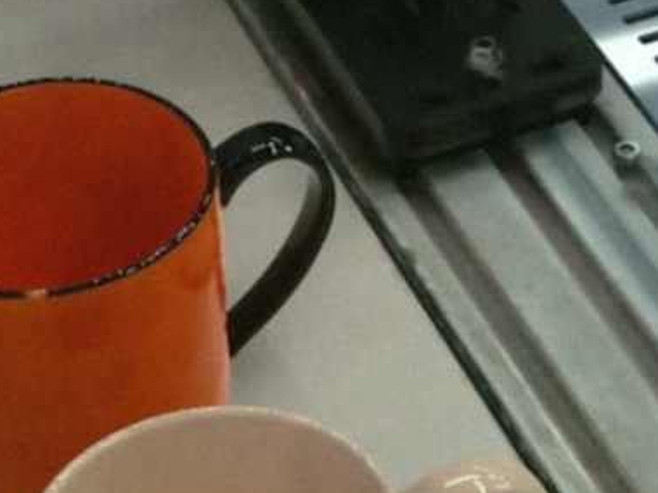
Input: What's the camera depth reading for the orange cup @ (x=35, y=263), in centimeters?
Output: 92.0 cm
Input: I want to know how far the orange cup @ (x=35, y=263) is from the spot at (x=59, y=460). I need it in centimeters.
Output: 8.0 cm
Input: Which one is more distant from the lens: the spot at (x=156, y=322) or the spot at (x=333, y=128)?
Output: the spot at (x=333, y=128)
